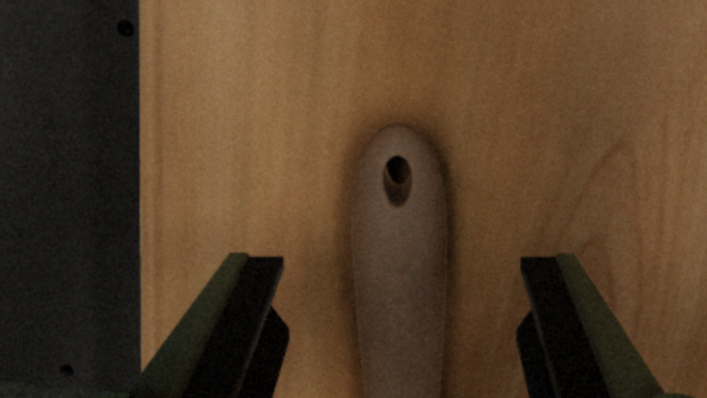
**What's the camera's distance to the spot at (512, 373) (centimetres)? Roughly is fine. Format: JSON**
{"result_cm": 20}

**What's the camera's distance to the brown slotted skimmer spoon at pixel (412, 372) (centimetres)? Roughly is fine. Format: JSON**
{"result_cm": 18}

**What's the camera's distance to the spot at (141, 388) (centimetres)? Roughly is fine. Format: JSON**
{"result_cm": 11}

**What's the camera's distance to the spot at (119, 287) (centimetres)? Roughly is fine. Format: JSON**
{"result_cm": 49}

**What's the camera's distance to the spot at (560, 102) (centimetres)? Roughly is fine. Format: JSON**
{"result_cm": 17}

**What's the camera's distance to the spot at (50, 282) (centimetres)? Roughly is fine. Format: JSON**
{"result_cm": 49}

